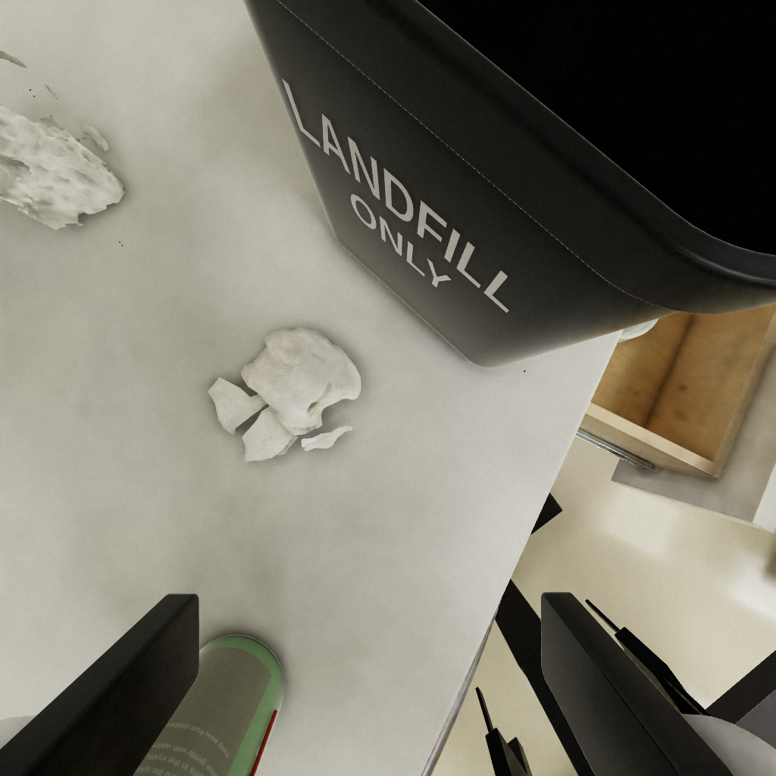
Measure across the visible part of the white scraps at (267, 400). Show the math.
Actual size ~ 9.2 cm
Opposite edges: (228, 431), (338, 346)
Apparent size = sqrt((338 - 228)**2 + (431 - 346)**2) = 139 px
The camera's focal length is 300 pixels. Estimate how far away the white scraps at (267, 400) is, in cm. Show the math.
Depth = focal length * actual size / apparent size = 300 * 9.2 / 139 = 19.9 cm
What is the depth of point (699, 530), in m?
1.04
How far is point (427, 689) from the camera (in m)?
0.20
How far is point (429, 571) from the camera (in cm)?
20.5
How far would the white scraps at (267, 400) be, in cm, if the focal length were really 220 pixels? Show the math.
Depth = focal length * actual size / apparent size = 220 * 9.2 / 139 = 14.6 cm
